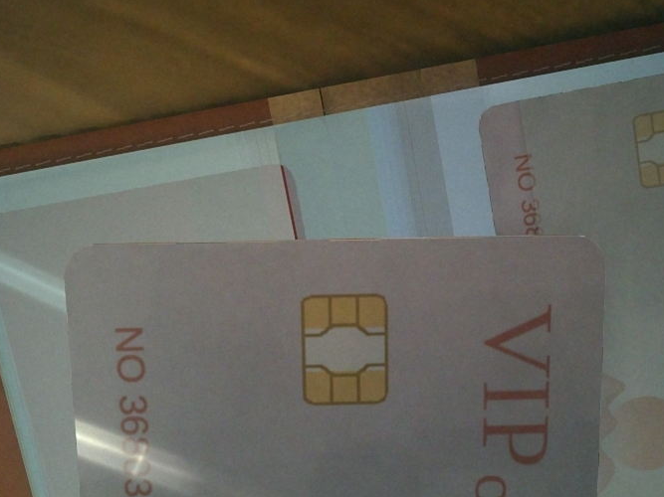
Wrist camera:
* **the surface at <154, 299> vs the white credit card at <515, 213> nearer:** the surface at <154, 299>
* **lens-to-surface at <113, 44> distance:** 14 centimeters
* **the surface at <552, 266> z distance from camera:** 8 centimeters
* **real distance the white credit card at <515, 213> to the surface at <226, 408>:** 6 centimeters
* **camera proximity the surface at <151, 82> vs the surface at <226, 408>:** the surface at <226, 408>
* **viewer distance to the surface at <121, 144>:** 14 centimeters
* **camera-to-surface at <387, 100> distance:** 14 centimeters
